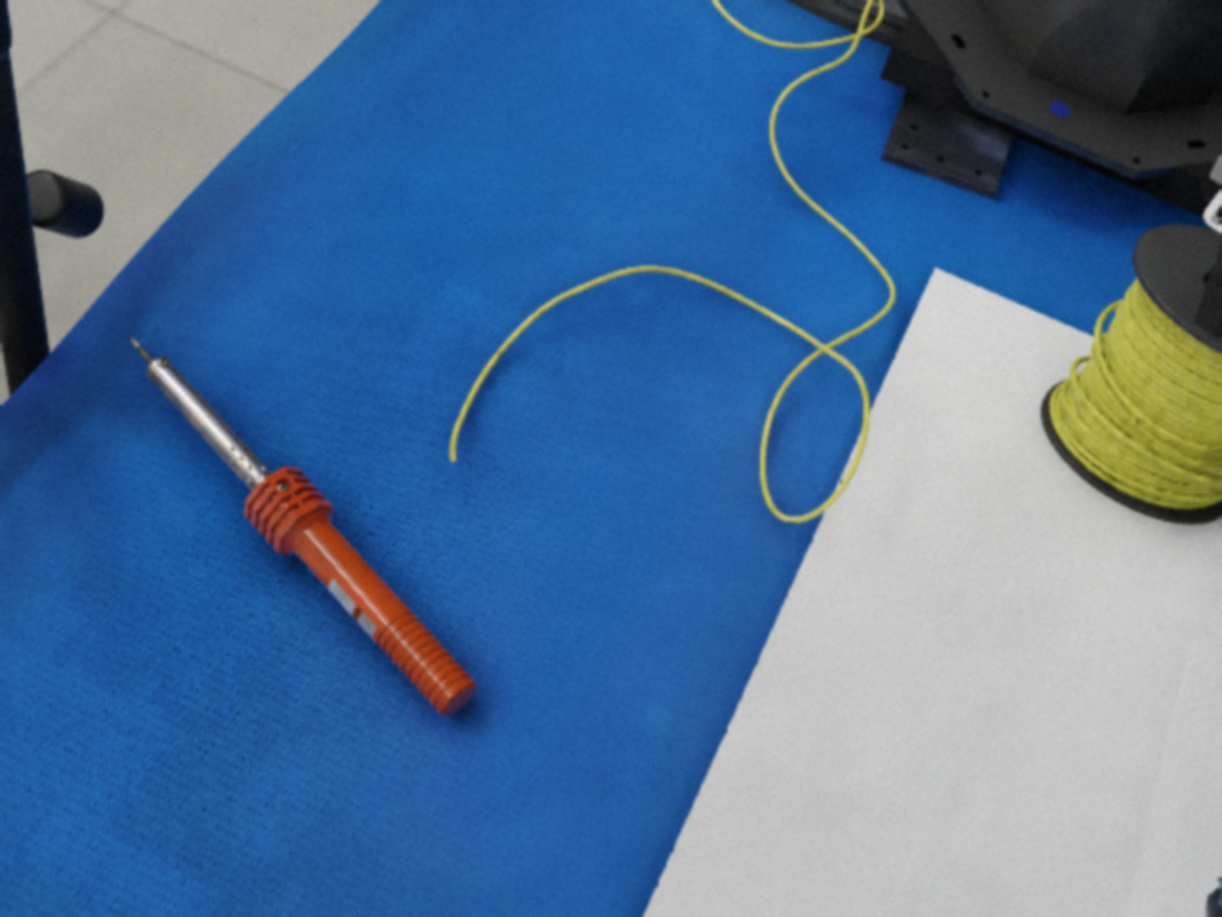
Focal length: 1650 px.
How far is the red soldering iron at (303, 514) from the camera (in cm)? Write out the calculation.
True size ≈ 2.6 cm
Endpoints: (270, 544), (324, 496)
Size in pixels = √((324 − 270)² + (544 − 496)²) = 72 px
Depth = focal length × true size ÷ size in pixels = 1650 × 2.6 ÷ 72 = 59.6 cm
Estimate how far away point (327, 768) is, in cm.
57.3
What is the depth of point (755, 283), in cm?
75.9
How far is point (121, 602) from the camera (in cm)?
59.8
